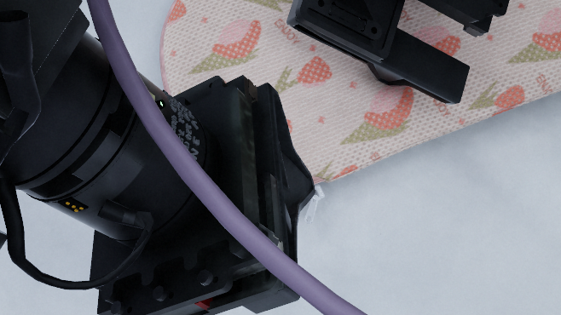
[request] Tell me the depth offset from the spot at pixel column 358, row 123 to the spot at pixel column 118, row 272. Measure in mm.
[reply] -199 mm.
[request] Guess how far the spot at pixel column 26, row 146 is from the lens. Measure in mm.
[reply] 199 mm.
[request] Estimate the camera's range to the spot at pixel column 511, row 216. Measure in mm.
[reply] 437 mm.
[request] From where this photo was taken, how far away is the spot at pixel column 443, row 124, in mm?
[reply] 426 mm.
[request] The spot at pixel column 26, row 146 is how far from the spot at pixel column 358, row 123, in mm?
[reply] 255 mm.
